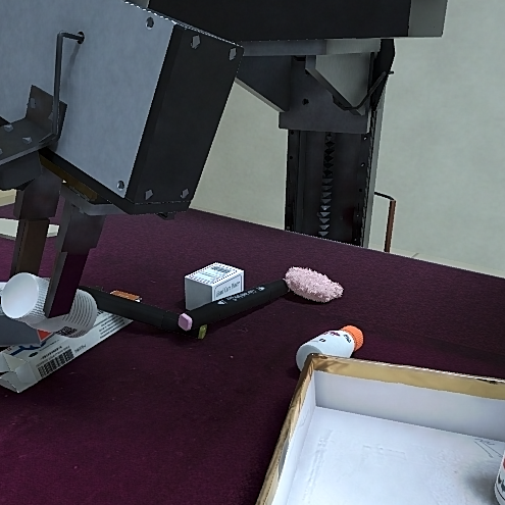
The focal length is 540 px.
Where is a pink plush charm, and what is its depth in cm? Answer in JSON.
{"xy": [307, 285], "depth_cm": 51.0}
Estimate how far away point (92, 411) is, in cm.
37.3
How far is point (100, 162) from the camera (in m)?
0.25
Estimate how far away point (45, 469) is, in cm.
32.3
